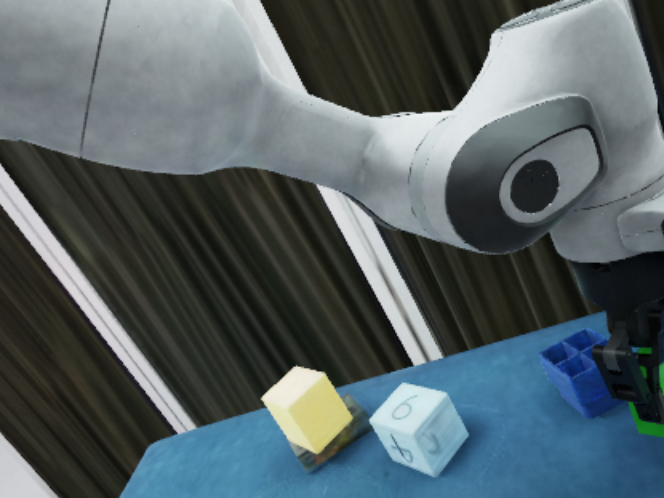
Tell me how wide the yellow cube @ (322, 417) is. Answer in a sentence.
The yellow cube @ (322, 417) is roughly 92 millimeters across.
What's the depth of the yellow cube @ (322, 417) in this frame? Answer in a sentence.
The yellow cube @ (322, 417) has a depth from the camera of 739 millimeters.
